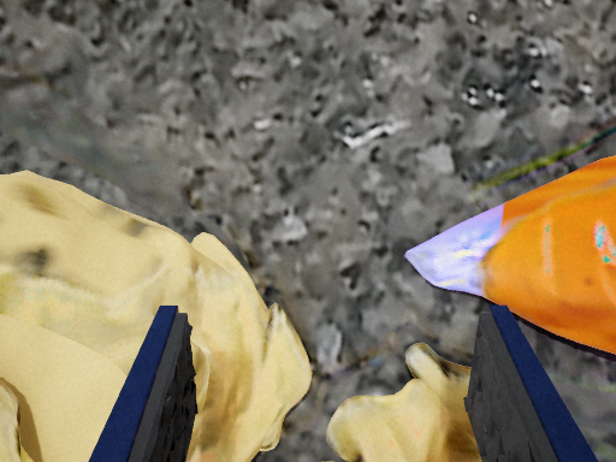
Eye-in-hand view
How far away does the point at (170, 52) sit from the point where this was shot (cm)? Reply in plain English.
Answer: 25.2 cm.
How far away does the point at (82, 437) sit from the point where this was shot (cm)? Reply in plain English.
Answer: 14.9 cm.
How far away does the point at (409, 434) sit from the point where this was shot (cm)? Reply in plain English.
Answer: 18.3 cm.
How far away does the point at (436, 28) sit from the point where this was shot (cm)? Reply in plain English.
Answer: 24.4 cm.
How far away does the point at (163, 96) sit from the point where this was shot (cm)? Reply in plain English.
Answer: 24.6 cm.
